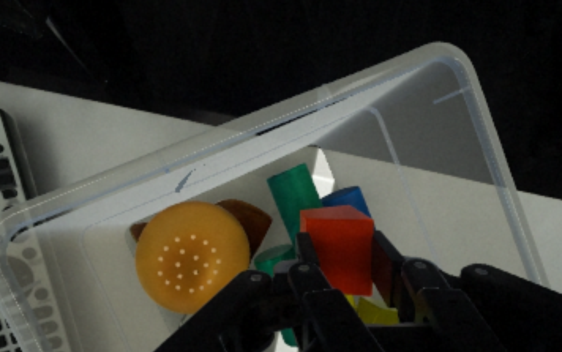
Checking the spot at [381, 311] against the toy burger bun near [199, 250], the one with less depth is the toy burger bun near [199, 250].
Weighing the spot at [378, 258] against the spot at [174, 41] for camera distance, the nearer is the spot at [378, 258].
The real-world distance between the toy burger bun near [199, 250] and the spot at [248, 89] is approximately 876 mm.
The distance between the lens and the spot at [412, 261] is 127 mm.
